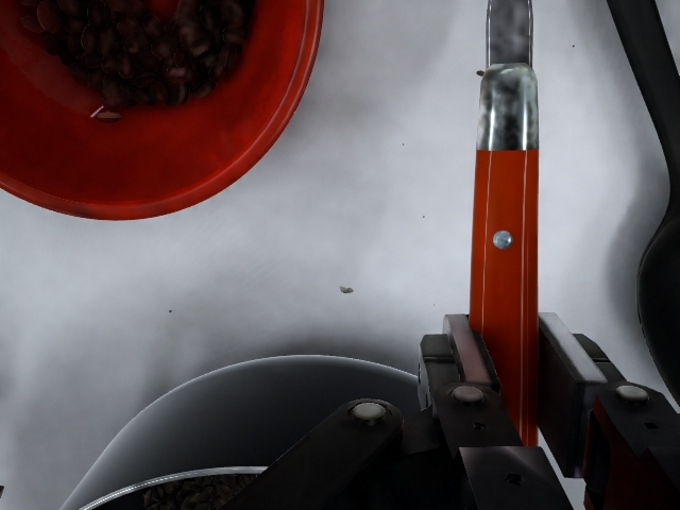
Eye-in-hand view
farther from lens, the beans at (213,20) or the red-handled spoon at (493,290) ... beans
farther from lens, the surface at (279,359) or the surface at (534,243) ... surface at (279,359)
farther from lens, the surface at (462,486) or the surface at (122,242) ... surface at (122,242)
farther from lens, the surface at (223,338) or the surface at (675,469) ... surface at (223,338)
spatial distance the surface at (223,338) to the beans at (213,20) (mm) ... 147
the red-handled spoon at (493,290) → the surface at (534,243) length (mm) ... 13
